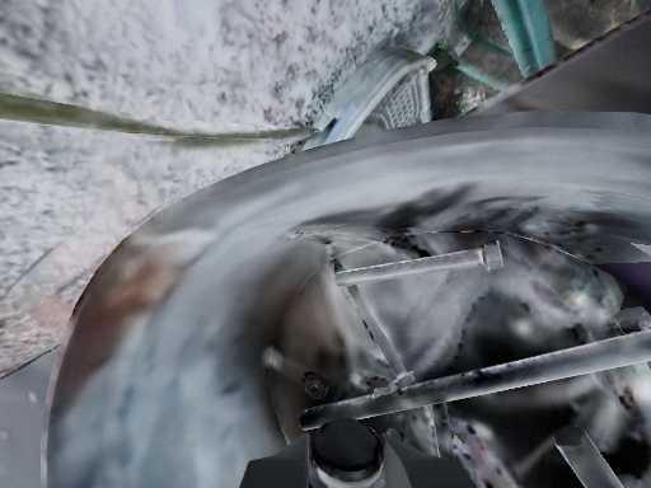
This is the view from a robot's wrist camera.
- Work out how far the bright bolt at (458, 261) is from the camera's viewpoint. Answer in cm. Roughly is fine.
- 11 cm
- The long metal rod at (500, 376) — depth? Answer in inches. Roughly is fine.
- 4 in
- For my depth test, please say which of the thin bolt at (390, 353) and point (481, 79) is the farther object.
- point (481, 79)
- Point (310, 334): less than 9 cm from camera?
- no
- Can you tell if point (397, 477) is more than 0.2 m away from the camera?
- no
